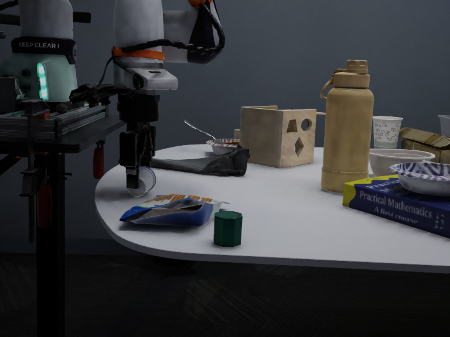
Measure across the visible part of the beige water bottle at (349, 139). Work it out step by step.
True size ≈ 8.9 cm
Edge pixels: (324, 138), (370, 141)
Size in pixels = √((370 - 324)² + (141 - 138)²) = 46 px
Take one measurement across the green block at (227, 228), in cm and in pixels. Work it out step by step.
True size ≈ 3.8 cm
Edge pixels: (213, 228), (241, 229)
Size in pixels = √((241 - 213)² + (229 - 228)²) = 28 px
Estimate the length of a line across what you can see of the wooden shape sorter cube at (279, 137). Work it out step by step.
True size ≈ 19.3 cm
Edge pixels: (239, 134), (314, 140)
Size in pixels = √((314 - 239)² + (140 - 134)²) = 75 px
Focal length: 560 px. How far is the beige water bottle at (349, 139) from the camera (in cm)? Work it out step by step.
Distance from the camera = focal length · true size / size in pixels = 560 · 8.9 / 46 = 108.3 cm
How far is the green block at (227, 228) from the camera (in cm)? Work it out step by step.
Distance from the camera = focal length · true size / size in pixels = 560 · 3.8 / 28 = 76.0 cm
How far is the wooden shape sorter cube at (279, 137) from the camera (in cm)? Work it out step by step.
Distance from the camera = focal length · true size / size in pixels = 560 · 19.3 / 75 = 144.1 cm
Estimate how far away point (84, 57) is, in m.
2.729
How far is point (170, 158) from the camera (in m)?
1.454
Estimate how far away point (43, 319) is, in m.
1.324
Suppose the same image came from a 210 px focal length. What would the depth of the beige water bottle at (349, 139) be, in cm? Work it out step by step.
Distance from the camera = focal length · true size / size in pixels = 210 · 8.9 / 46 = 40.6 cm
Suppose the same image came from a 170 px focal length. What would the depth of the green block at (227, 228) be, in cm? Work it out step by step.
Distance from the camera = focal length · true size / size in pixels = 170 · 3.8 / 28 = 23.1 cm
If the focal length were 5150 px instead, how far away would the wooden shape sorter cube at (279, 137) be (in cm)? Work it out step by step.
Distance from the camera = focal length · true size / size in pixels = 5150 · 19.3 / 75 = 1325.3 cm
